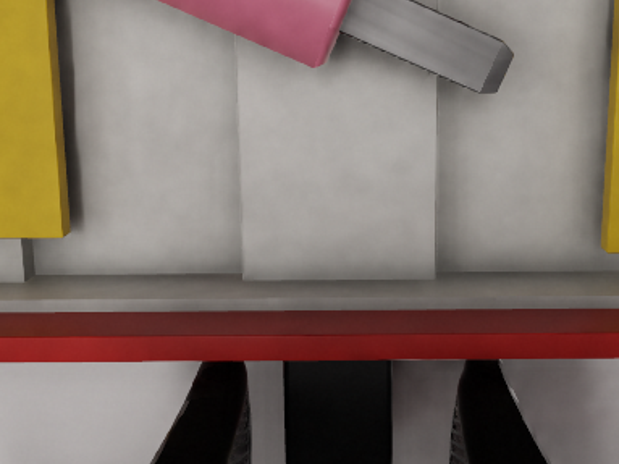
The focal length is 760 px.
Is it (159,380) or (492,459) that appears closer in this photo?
(492,459)

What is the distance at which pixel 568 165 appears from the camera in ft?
0.405

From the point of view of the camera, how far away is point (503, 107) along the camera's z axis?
4.79 inches

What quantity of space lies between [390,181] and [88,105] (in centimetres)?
5.1

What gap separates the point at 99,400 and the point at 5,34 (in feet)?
0.226

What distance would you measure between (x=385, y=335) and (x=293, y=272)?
2.4 centimetres

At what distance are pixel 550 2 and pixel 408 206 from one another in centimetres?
4.0

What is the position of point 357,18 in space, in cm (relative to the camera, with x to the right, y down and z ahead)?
(0.7, -2.9, 10.2)

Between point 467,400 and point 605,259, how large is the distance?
4.1 centimetres

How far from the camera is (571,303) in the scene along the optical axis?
11.6cm

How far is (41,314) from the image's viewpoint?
120 millimetres

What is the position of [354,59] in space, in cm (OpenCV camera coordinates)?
(0.7, -2.7, 11.7)

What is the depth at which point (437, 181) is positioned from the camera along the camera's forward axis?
12.5 cm

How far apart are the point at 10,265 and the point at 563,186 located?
0.093 metres

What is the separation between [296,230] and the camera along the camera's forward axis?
0.409 feet

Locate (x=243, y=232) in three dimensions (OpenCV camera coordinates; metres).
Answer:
(-0.011, 0.000, 0.125)

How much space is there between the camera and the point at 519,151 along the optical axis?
4.85 inches

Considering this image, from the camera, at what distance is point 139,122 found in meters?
0.126

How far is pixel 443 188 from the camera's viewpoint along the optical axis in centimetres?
12.6
